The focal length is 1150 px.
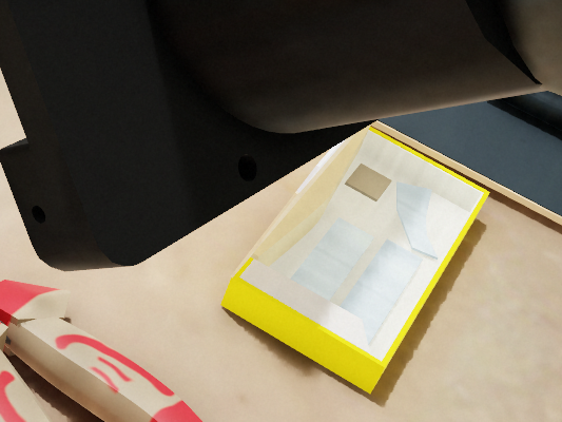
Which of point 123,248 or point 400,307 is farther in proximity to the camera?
point 400,307

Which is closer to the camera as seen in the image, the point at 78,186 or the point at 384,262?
the point at 78,186

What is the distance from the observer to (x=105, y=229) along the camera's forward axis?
146 mm

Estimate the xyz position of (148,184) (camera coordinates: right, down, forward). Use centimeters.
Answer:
(-1.8, -0.4, 15.2)

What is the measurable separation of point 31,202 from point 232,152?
3.1 cm

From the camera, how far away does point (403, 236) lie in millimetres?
427

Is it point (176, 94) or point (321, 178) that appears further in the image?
point (321, 178)

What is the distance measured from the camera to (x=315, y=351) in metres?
0.366

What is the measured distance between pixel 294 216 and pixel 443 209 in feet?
0.258

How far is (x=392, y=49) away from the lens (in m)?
0.140

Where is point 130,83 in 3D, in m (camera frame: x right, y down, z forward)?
(-0.020, -0.017, 0.151)

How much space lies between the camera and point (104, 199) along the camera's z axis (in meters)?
0.146

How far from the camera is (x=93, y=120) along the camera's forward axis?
14.6 centimetres

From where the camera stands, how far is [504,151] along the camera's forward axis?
484 mm

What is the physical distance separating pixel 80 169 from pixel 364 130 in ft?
1.018

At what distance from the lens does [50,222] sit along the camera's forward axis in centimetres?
14.9

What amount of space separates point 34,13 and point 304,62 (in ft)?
0.113
